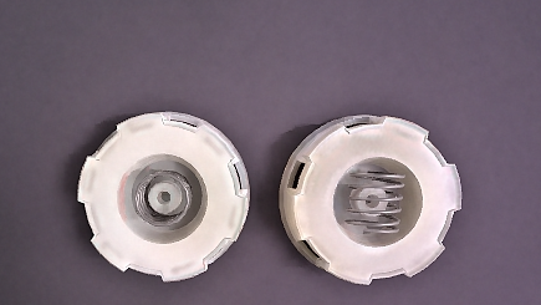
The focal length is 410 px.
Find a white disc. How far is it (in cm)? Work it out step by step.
Pixel: (203, 146)
Edges: (103, 256), (223, 135)
Size in the image = √((223 − 103)² + (256 − 135)²) = 170 px
Actual size ≈ 6.2 cm
Depth = focal length × actual size / size in the image = 410 × 6.2 / 170 = 15.0 cm
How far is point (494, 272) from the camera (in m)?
0.17
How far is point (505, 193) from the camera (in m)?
0.17
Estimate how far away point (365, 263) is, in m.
0.15
